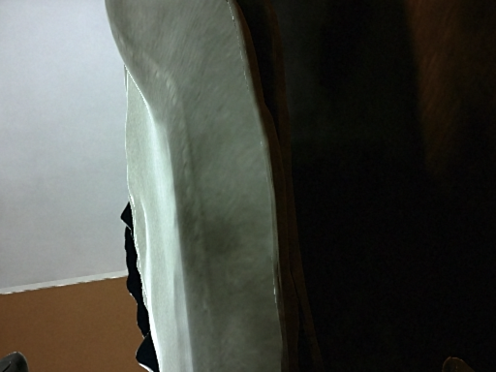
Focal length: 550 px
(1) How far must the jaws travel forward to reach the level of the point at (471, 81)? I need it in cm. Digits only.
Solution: 2.6
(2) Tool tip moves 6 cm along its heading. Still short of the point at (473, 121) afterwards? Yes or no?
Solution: no
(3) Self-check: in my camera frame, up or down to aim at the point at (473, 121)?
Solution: up
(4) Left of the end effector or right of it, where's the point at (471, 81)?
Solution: right
